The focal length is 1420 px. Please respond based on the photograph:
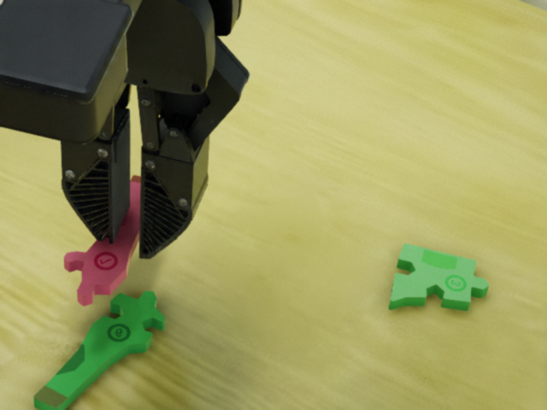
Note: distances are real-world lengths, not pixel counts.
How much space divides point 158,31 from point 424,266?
9.37 inches

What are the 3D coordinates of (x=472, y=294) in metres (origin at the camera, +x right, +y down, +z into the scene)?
(0.102, 0.046, 0.730)

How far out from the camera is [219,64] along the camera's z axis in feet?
1.932

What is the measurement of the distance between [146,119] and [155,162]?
26 millimetres

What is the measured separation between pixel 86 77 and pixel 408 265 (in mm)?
319

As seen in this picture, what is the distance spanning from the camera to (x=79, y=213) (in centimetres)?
66.3

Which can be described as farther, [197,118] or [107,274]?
[107,274]

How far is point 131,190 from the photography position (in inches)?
27.45

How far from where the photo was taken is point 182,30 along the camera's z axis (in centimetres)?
55.2

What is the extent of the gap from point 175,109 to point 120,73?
13.2 cm

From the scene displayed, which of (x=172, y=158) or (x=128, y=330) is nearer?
(x=172, y=158)

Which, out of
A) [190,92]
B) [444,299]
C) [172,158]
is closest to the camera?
[190,92]

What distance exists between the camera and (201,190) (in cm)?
65.2

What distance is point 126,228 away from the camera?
67.9 centimetres

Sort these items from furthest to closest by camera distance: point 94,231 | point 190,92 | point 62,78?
1. point 94,231
2. point 190,92
3. point 62,78

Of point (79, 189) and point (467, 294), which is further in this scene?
point (467, 294)

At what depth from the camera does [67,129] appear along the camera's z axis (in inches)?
18.29

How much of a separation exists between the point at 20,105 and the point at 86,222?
0.208m

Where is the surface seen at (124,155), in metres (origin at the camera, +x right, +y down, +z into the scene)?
(-0.068, -0.023, 0.653)

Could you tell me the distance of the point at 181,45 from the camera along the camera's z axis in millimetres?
557

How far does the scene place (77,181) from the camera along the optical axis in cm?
64.8

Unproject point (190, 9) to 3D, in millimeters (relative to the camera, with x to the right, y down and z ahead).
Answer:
(-32, -75, 543)
